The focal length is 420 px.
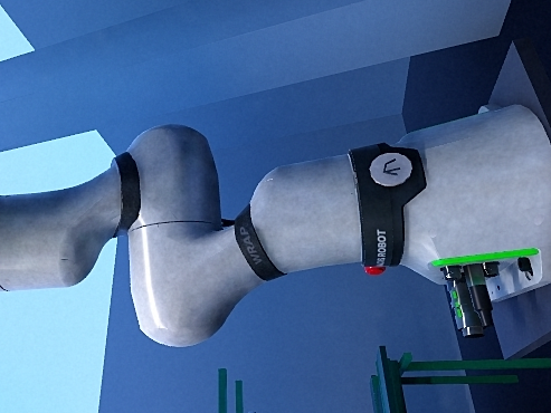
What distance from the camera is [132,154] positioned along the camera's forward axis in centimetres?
45.1

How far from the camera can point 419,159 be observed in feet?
1.352

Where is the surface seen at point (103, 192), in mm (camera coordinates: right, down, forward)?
(-182, -14, 418)

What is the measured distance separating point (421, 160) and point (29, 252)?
0.380m

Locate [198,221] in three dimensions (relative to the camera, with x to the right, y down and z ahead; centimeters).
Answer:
(-8.5, 1.8, 44.0)

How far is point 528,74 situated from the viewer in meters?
0.417

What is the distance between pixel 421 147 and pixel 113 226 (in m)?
0.313

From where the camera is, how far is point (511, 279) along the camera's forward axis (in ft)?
1.503

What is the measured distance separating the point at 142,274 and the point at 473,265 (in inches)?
12.33

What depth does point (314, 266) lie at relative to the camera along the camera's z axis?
444mm

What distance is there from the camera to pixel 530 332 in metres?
0.452

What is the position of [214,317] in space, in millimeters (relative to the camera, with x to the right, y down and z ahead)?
(-67, 116, 424)

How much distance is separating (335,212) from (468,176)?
106 mm

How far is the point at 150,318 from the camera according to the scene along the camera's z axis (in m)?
0.410

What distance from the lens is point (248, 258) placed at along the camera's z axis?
415 mm

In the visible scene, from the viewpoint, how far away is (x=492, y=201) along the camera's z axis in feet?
1.291
